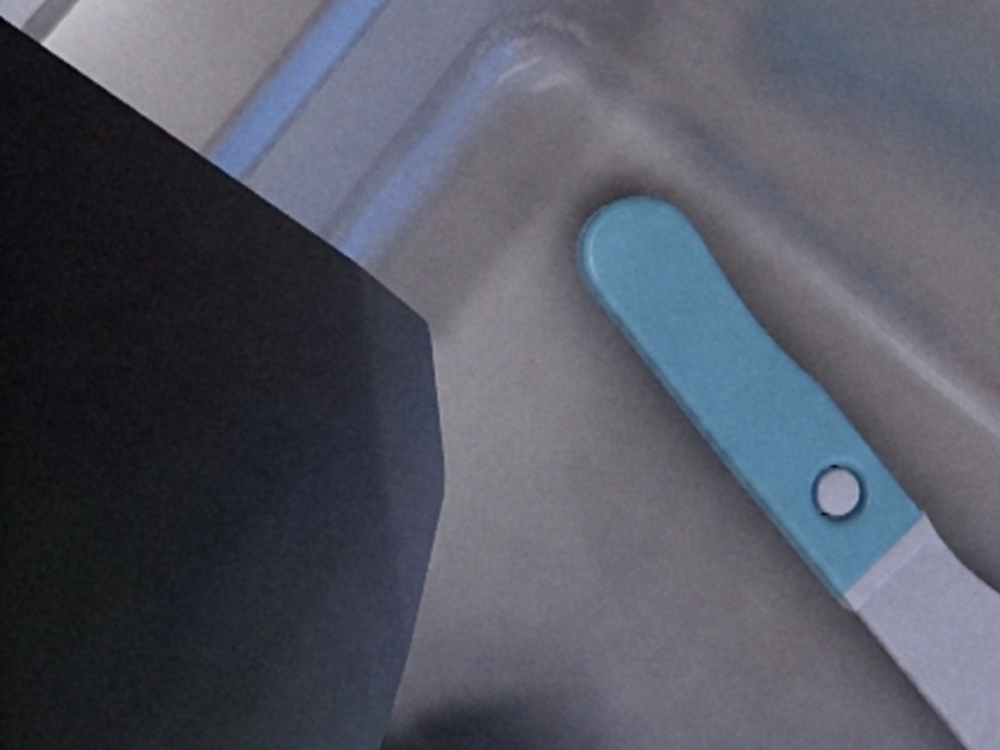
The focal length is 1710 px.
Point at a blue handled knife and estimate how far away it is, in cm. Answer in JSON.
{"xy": [684, 311], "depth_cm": 19.3}
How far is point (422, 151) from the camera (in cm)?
19.1
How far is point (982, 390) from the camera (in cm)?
20.8
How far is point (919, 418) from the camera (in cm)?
20.7
